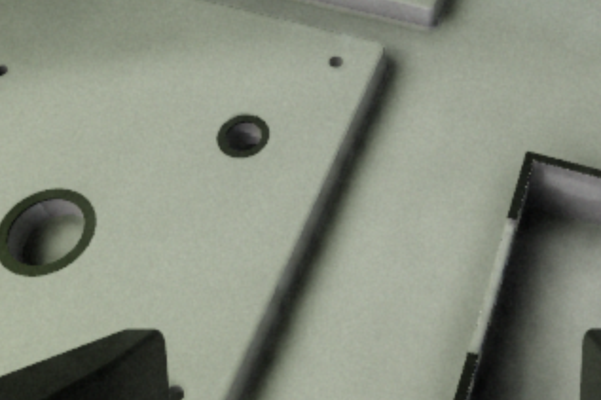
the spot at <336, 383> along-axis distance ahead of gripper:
67 millimeters
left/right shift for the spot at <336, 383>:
12 millimeters to the left
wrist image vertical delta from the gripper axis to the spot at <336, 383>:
38 millimeters down
